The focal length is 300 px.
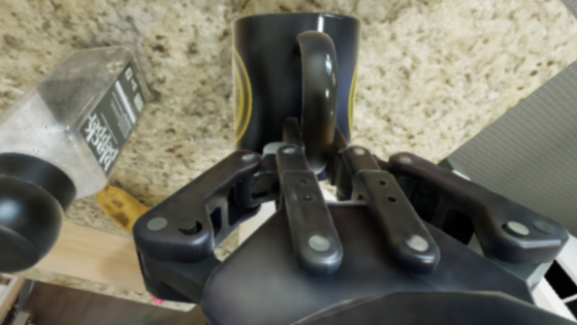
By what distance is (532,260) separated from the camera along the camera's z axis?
9.7cm

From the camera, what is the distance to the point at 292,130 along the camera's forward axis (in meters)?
0.154

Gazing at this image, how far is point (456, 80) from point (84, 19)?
1.084 feet

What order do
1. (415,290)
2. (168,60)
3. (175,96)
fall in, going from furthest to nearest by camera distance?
(175,96) → (168,60) → (415,290)

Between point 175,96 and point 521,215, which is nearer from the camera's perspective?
point 521,215

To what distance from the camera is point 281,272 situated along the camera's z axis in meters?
0.079

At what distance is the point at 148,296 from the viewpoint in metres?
0.790

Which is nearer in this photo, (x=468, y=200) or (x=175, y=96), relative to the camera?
(x=468, y=200)

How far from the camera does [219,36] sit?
0.802 ft

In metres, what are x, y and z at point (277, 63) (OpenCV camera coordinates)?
(-0.007, -0.056, 0.167)

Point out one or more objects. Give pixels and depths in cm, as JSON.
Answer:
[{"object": "black pepper container", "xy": [83, 121], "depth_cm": 17.0}]

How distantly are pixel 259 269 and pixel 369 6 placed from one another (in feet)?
0.766

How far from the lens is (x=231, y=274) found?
78 millimetres

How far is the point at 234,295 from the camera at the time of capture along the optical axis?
7.3cm

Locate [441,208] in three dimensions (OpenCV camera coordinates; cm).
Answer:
(5.6, 1.7, 12.1)

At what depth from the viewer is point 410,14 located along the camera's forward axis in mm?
250

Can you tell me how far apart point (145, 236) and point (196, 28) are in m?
0.206

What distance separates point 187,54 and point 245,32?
10.3cm
